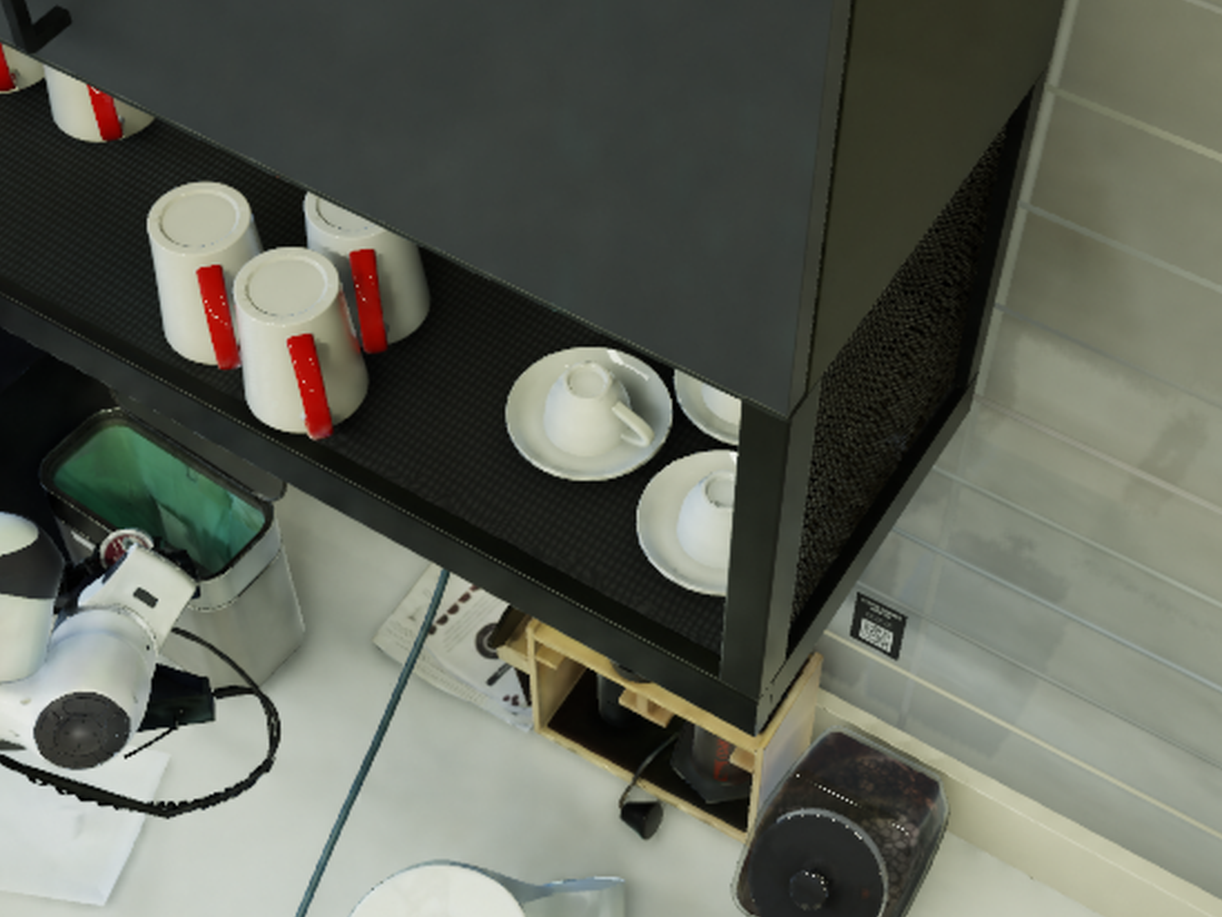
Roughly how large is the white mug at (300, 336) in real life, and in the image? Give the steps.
Real size ≈ 13.5 cm
Edges: (289, 247), (313, 437)
Size in pixels = √((313 − 289)² + (437 − 247)²) = 192 px
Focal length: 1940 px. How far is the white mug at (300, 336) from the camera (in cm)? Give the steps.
Distance = focal length × real size / size in pixels = 1940 × 13.5 / 192 = 136.4 cm
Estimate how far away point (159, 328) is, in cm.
145.6
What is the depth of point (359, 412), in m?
1.410
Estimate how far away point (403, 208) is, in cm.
109.2
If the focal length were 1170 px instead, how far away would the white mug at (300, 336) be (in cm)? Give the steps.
Distance = focal length × real size / size in pixels = 1170 × 13.5 / 192 = 82.3 cm
